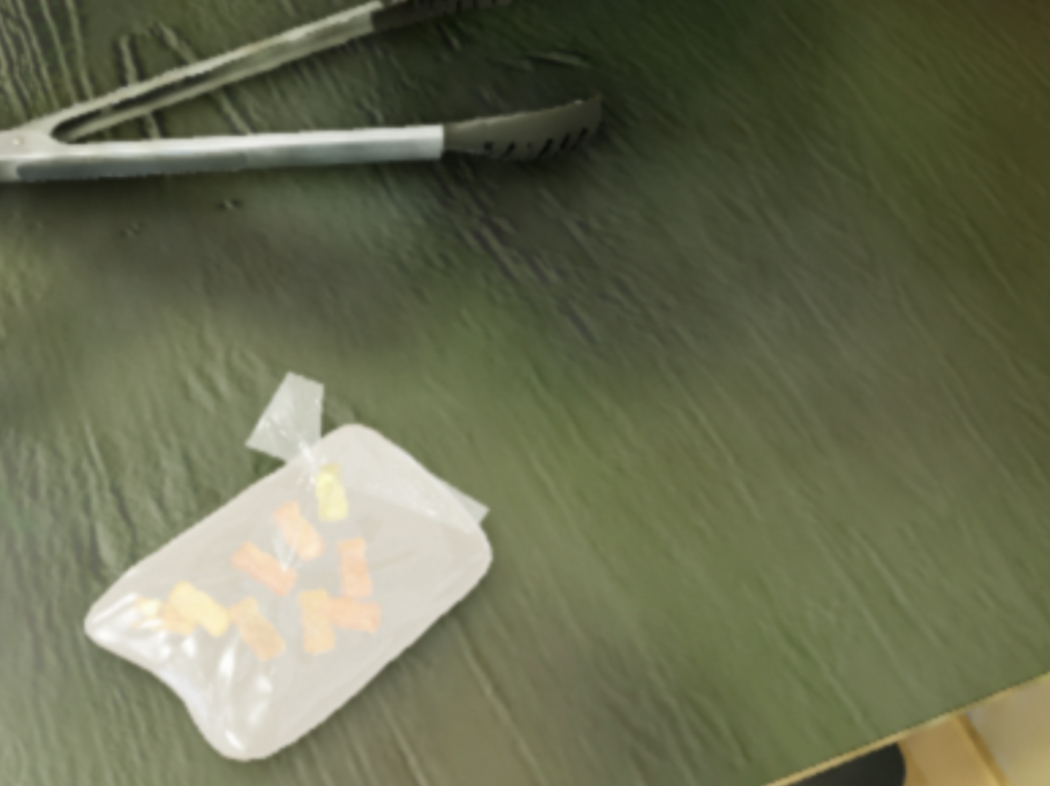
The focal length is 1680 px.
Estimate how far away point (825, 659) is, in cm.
68.3
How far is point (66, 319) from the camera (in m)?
0.74
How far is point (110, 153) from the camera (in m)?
0.78
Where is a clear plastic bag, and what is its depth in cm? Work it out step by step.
Location: (191, 610)
Opposite edges: (214, 514), (389, 660)
Span in the image = sqrt((389 - 214)**2 + (660 - 514)**2) = 228 px
Actual span ~ 9.3 cm
Depth = focal length * actual span / span in the image = 1680 * 9.3 / 228 = 68.5 cm
